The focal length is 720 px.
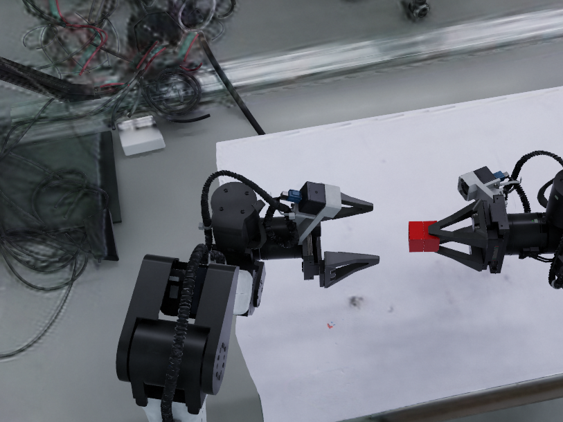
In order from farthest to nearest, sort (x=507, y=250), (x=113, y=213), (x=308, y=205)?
(x=113, y=213) → (x=507, y=250) → (x=308, y=205)

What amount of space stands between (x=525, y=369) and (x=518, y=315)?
0.08 metres

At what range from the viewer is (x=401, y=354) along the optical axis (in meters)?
1.04

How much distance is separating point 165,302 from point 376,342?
1.419 feet

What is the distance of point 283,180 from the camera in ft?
3.94

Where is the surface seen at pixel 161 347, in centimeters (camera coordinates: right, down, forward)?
(-10.9, 12.4, 65.0)

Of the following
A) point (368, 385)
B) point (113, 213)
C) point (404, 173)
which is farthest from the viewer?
point (113, 213)

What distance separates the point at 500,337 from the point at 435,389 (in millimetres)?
130

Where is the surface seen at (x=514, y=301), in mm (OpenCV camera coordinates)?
(352, 136, 1073)

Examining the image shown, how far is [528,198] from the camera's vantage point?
3.817 feet

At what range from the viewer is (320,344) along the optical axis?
41.44 inches

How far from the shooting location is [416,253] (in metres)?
1.12

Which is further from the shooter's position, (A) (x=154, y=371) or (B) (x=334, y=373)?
(B) (x=334, y=373)

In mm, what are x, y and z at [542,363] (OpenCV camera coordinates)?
(379, 221, 1022)

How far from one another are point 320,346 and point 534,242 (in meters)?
0.34

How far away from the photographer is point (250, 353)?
1050 millimetres

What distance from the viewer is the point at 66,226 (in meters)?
1.84

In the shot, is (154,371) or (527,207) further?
(527,207)

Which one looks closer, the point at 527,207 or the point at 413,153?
the point at 527,207

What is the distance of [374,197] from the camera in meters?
1.18

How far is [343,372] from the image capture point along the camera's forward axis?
3.376 ft

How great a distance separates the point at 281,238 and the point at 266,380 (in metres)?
0.23

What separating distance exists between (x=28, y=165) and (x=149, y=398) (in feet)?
4.61
